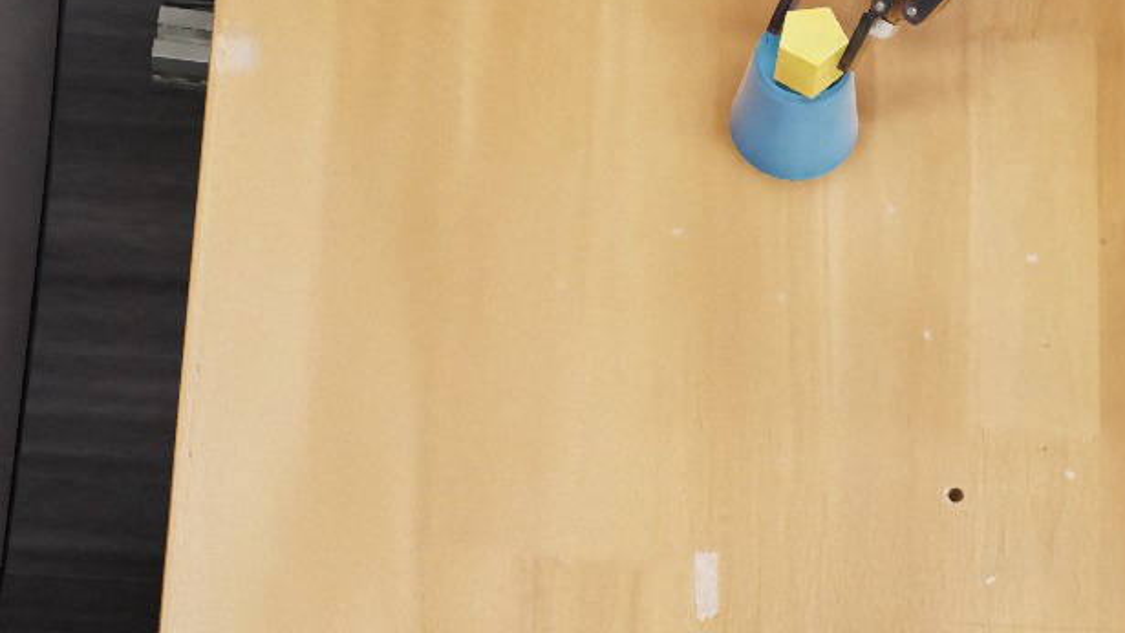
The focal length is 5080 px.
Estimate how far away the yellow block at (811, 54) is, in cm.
306.0
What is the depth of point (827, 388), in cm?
296.8
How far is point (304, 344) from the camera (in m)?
2.961
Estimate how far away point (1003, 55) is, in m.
3.089
